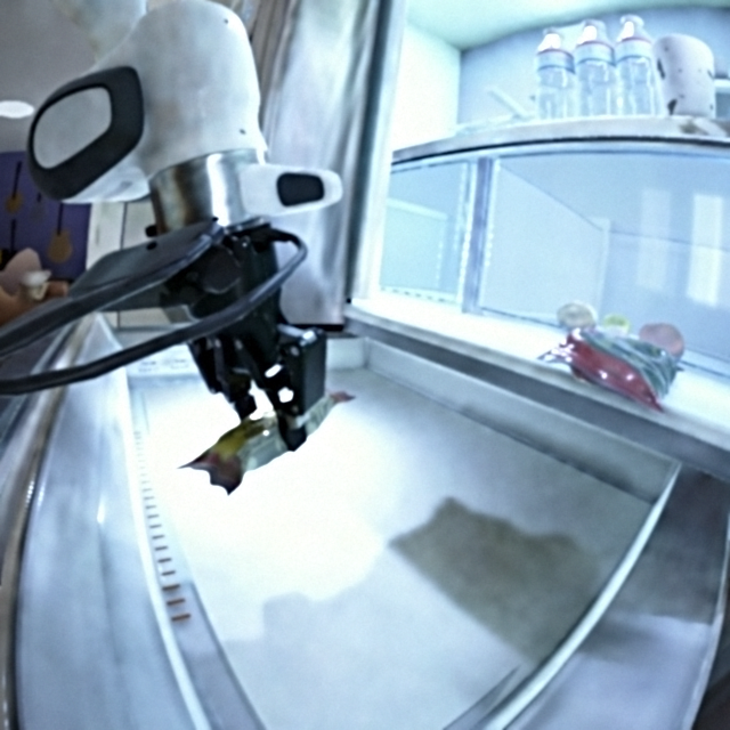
Estimate the distance from the camera to the packet at (236, 454). Report lengths in centimeters. Answer: 26.1 cm
What's the z-distance of the cup at (682, 90) from the camera? Report lengths in centimeters. Answer: 19.1 cm
How far is the cup at (682, 90) located from point (578, 391)? Report lengths in centimeters. Answer: 32.2 cm
If you measured from the camera, how much farther would point (463, 126) be than point (250, 205)? Report lengths in centimeters. Answer: 38.0 cm
